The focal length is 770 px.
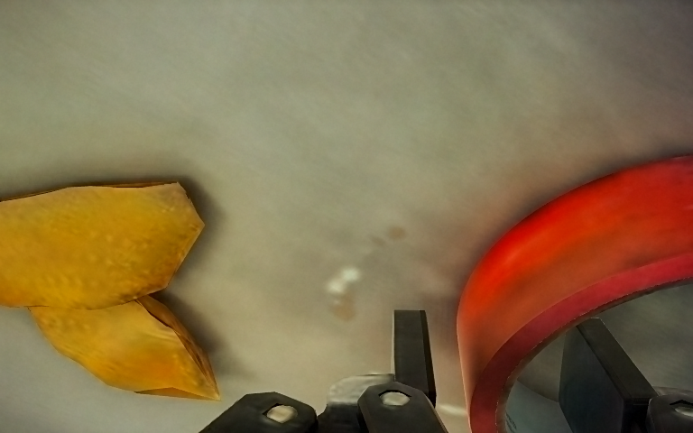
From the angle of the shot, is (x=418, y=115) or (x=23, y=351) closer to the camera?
(x=418, y=115)

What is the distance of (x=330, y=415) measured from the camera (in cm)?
12.7

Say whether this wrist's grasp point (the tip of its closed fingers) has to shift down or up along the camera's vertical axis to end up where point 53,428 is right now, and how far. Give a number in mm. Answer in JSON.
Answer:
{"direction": "down", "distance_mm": 29}

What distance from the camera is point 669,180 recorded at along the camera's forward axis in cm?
14.0

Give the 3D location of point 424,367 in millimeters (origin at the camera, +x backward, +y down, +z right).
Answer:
(-138, 27, 14)

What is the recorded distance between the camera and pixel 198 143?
14.8cm

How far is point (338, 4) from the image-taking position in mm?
128

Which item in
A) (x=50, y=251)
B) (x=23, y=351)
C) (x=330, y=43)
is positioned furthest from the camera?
(x=23, y=351)

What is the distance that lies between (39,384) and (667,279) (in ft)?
0.515

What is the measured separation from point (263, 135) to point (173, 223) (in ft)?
0.088

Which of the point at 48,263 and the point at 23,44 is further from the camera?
the point at 48,263

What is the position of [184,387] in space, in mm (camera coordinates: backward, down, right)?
(-187, 42, -40)

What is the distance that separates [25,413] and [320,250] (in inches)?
4.15

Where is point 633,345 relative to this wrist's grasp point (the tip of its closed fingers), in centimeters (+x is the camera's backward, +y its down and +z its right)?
(-1.3, 0.1, 3.6)

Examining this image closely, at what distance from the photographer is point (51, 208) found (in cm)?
15.4

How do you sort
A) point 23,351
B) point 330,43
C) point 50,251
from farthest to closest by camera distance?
point 23,351 → point 50,251 → point 330,43

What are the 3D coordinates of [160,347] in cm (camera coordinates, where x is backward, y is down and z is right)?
(-17.9, 3.1, -4.4)

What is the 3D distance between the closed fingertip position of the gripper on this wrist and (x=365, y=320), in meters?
0.030

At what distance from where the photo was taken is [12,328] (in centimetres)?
18.7

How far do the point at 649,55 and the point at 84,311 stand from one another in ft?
0.419

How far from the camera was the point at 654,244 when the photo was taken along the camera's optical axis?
0.131 m

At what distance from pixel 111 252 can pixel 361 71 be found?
0.210 ft

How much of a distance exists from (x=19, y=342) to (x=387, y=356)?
9.2 centimetres

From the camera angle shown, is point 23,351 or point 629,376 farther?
point 23,351

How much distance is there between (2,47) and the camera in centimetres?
13.6

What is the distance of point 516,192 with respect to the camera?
153 millimetres

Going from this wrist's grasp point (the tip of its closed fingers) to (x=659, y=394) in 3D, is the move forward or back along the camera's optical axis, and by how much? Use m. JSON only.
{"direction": "back", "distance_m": 0.032}
